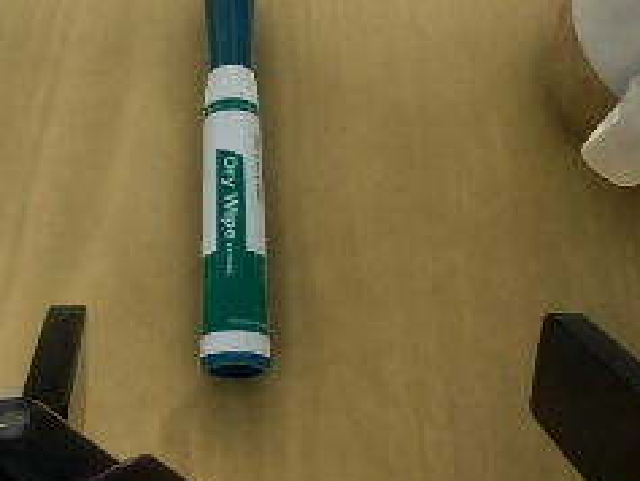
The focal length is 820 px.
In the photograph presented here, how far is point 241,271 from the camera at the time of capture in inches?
9.06

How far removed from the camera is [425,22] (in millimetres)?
300

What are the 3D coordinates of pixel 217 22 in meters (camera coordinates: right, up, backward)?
(-0.034, 0.072, -0.265)

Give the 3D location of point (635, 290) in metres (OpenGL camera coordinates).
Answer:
(0.092, -0.014, -0.275)

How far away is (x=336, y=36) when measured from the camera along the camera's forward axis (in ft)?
0.953

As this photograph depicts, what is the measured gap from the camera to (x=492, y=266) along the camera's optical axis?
0.269 m

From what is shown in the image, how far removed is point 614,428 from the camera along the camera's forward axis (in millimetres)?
146

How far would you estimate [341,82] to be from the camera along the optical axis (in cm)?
28.4

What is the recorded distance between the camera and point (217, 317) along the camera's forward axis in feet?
0.739

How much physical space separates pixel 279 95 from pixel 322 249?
56 mm

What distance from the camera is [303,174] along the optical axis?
26.7 centimetres

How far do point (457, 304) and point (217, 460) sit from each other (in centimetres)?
8.6

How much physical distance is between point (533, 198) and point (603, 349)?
133mm
